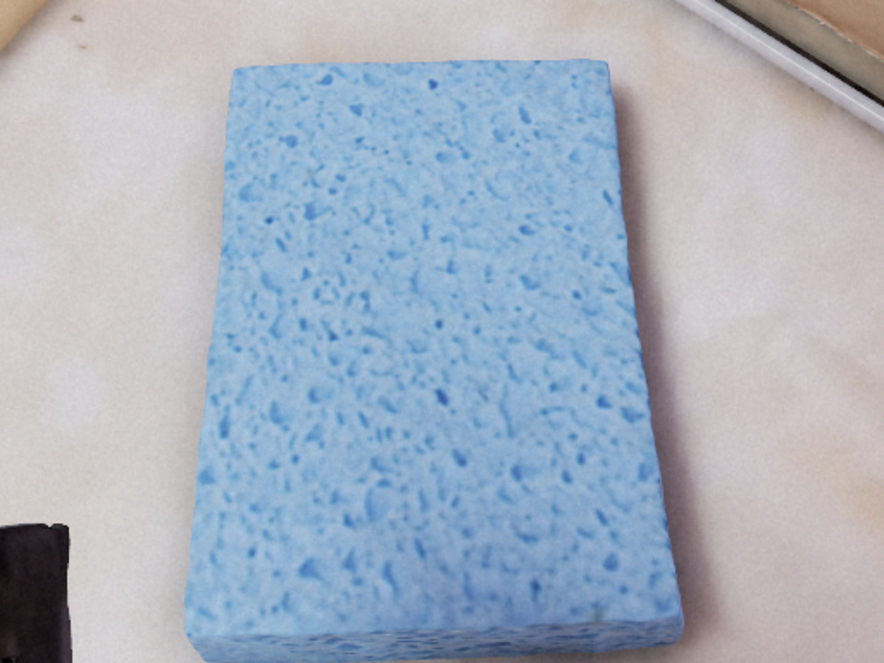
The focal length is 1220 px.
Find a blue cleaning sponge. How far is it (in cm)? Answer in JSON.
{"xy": [507, 422], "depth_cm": 19.6}
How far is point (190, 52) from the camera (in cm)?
26.0
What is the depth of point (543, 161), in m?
0.23
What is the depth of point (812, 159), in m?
0.24
